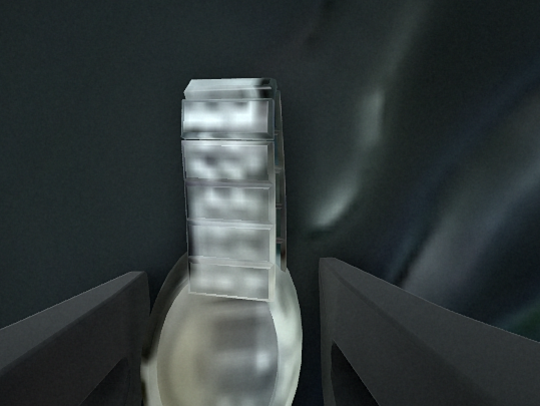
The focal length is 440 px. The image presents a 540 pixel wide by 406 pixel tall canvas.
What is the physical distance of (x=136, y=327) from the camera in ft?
0.23

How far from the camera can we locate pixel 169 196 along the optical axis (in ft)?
0.27

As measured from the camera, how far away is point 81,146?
0.265 ft

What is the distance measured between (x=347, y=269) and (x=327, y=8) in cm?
4.6

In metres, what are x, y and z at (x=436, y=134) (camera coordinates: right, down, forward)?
(0.027, -0.011, 0.073)

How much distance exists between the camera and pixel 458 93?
2.80 inches

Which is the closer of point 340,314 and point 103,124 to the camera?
point 340,314

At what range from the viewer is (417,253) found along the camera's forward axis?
2.85 inches

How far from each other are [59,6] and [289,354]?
2.79 inches

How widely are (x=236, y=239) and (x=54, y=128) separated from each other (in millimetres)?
43

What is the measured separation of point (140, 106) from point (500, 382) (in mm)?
71

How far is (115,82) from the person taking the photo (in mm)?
79

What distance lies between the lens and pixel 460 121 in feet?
0.23

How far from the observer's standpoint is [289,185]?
0.08 m

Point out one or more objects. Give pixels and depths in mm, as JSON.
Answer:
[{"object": "silver wristwatch", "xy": [229, 269], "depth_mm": 64}]

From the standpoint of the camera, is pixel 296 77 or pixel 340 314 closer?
pixel 340 314

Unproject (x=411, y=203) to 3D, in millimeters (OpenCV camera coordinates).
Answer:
(23, 0, 74)
